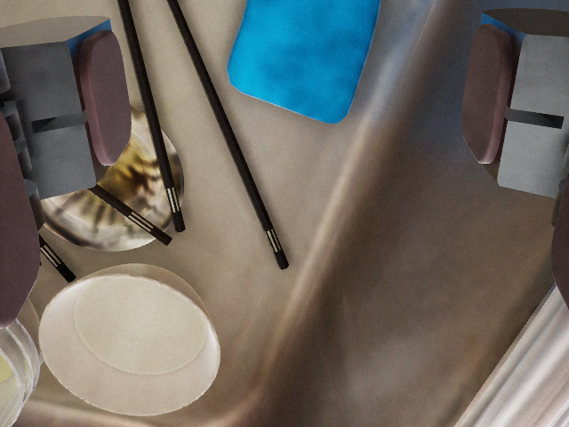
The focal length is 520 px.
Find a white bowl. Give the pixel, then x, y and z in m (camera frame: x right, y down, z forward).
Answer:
(109, 337), at (-0.130, 0.092, 0.386)

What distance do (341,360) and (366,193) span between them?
0.340ft

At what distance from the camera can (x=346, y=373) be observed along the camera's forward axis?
29.0 centimetres

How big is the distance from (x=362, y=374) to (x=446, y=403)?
0.270ft

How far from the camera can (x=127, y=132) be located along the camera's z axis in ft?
0.47

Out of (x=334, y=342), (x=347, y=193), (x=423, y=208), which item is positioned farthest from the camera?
(x=347, y=193)

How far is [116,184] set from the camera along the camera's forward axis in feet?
1.23

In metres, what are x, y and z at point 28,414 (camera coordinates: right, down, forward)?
(-0.220, 0.173, 0.446)

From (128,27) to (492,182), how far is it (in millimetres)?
223

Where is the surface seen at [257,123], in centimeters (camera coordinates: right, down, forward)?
(-1.8, -5.9, 34.0)

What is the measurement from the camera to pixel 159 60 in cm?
32.2

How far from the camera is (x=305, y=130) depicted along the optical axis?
341mm

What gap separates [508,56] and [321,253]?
0.884 ft

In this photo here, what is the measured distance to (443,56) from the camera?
0.27m

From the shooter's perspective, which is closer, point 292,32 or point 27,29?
point 27,29

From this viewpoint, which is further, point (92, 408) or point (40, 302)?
point (92, 408)

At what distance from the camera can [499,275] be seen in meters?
0.18

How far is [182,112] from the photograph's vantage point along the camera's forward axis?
338 mm

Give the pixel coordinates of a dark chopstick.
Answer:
[252, 191]
